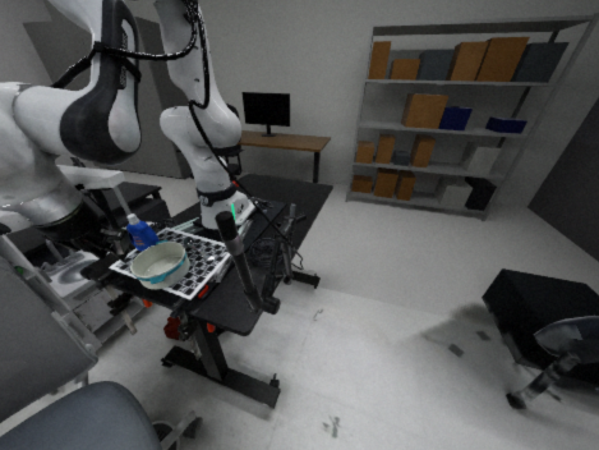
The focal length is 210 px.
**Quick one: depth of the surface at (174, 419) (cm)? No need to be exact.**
99 cm

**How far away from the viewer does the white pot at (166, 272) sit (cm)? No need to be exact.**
54 cm

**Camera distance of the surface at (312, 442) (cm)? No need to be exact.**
93 cm

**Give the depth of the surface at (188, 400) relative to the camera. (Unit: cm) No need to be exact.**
105 cm

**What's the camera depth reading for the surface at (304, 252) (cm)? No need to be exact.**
195 cm

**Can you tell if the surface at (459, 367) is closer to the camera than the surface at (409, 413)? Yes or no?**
no

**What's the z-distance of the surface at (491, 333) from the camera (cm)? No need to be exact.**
132 cm

